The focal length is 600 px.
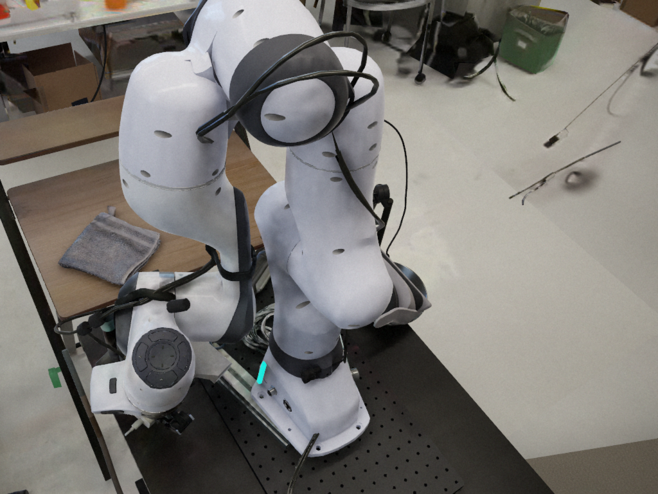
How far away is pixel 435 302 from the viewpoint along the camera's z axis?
2.330 m

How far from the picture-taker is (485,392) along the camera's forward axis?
208.3cm

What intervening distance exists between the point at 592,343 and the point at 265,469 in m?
1.698

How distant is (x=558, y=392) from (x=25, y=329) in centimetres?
186.9

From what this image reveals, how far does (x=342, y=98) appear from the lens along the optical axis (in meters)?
0.532

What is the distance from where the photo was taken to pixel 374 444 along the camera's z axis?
106.7 cm

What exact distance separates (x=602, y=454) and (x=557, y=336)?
46.9 centimetres

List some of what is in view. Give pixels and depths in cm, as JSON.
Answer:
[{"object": "grey towel", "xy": [127, 250], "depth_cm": 137.7}]

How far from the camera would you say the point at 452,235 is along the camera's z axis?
259.4cm

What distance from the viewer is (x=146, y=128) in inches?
21.90

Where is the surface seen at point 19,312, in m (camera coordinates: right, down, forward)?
(-1.077, 0.229, 2.073)

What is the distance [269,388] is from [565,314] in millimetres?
1702

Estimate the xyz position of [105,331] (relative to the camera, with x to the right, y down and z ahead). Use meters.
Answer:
(-0.351, 0.133, 0.936)

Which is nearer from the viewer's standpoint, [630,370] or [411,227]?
[630,370]

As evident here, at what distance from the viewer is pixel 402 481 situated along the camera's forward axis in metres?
1.028

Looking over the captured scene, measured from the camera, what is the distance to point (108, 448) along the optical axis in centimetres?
179.4

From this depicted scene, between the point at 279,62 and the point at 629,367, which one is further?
the point at 629,367

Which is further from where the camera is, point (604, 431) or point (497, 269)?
point (497, 269)
